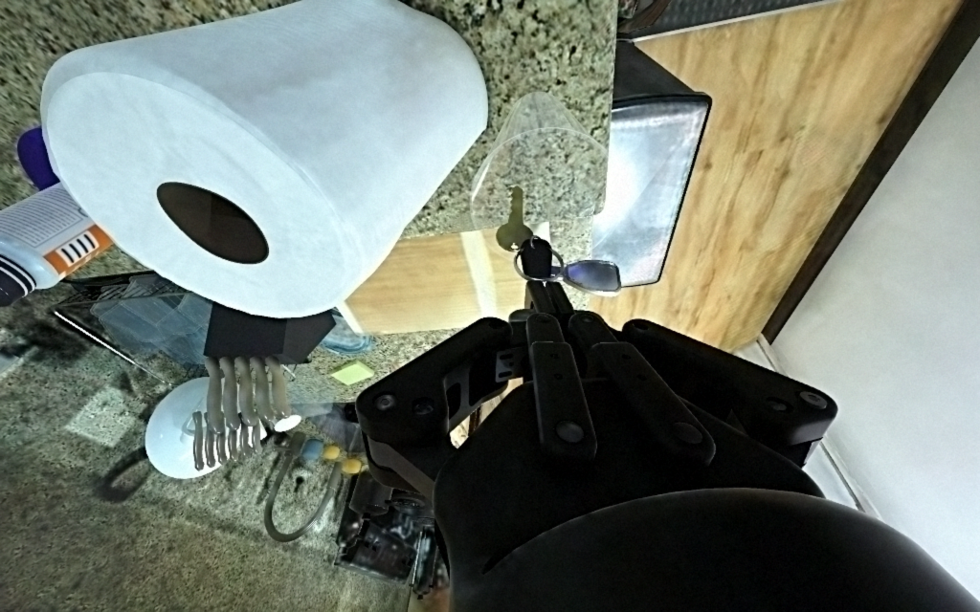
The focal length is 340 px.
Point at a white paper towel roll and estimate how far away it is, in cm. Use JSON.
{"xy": [319, 190], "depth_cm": 15.2}
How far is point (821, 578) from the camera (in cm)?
3.2
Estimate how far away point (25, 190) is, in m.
0.49
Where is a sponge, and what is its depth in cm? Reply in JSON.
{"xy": [357, 371], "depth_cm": 96.9}
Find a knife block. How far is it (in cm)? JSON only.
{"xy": [277, 335], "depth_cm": 63.5}
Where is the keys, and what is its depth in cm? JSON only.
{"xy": [536, 266], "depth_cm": 18.5}
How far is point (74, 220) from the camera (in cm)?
25.1
